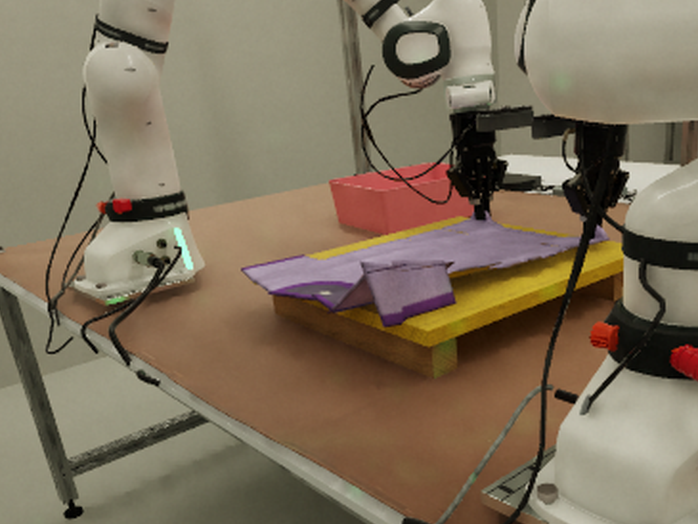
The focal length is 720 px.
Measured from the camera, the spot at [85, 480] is 2.2 metres away.
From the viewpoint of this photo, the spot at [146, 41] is 1.3 metres away.
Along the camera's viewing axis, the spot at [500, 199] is 1.9 metres out.
